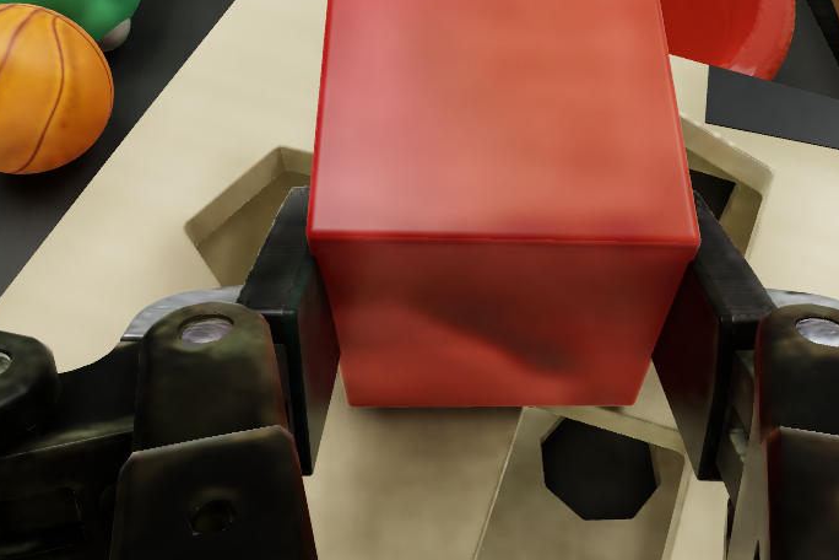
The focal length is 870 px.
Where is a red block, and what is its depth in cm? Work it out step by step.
Pixel: (537, 105)
Opposite edges: (311, 176), (690, 176)
Span in the image = 690 - 311 = 379 px
Physical span ≈ 4.5 cm
Distance = focal length * physical span / span in the image = 870 * 4.5 / 379 = 10.3 cm
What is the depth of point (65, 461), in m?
0.076
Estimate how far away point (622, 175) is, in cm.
10.3
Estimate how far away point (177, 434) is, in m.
0.067
